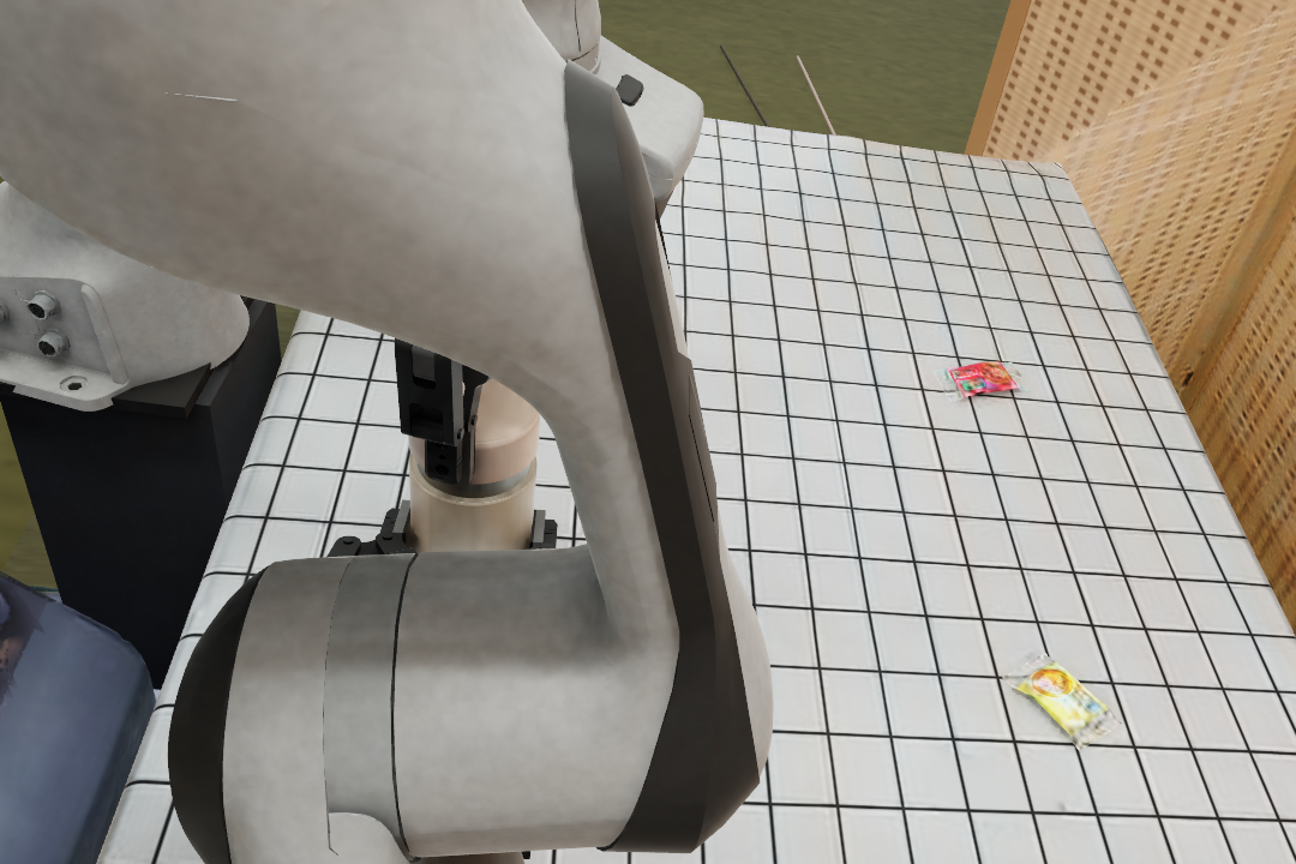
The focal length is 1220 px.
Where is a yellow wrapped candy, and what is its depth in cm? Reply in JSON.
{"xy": [1092, 713], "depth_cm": 75.3}
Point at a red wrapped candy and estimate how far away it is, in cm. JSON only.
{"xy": [978, 377], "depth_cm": 99.4}
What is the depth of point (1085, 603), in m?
0.832
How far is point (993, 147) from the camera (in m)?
1.777
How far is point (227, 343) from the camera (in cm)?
86.4
